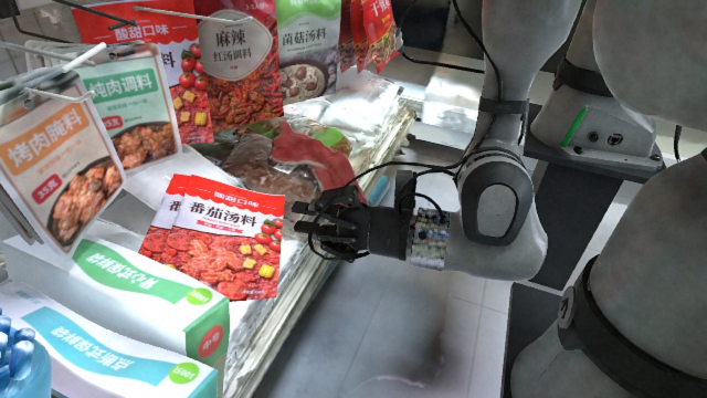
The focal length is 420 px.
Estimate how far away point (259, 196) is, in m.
0.700
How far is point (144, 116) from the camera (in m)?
0.505
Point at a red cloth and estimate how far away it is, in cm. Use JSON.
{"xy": [318, 159], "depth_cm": 76.6}
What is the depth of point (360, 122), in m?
1.051
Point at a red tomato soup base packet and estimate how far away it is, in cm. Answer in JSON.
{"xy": [225, 260], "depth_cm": 55.3}
